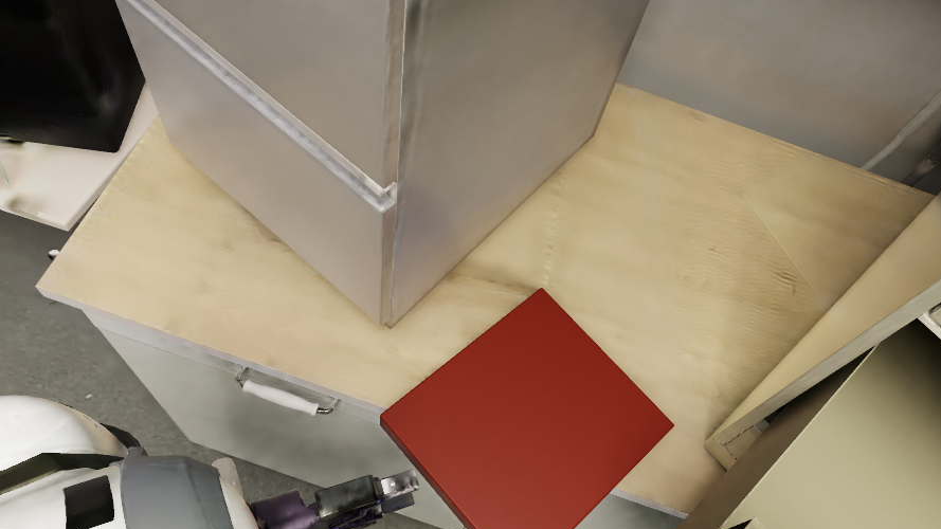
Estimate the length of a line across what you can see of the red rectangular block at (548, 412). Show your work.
Actual size ~ 27.0 cm
Opposite edges: (443, 501), (612, 359)
Apparent size = sqrt((612 - 443)**2 + (501 - 359)**2) = 221 px
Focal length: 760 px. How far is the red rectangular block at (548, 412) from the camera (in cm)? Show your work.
Distance = focal length * actual size / apparent size = 760 * 27.0 / 221 = 92.9 cm
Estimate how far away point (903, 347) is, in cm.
93.7
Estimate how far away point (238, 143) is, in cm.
82.6
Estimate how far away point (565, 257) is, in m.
1.073
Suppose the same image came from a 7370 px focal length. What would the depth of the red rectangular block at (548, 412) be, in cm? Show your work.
Distance = focal length * actual size / apparent size = 7370 * 27.0 / 221 = 900.4 cm
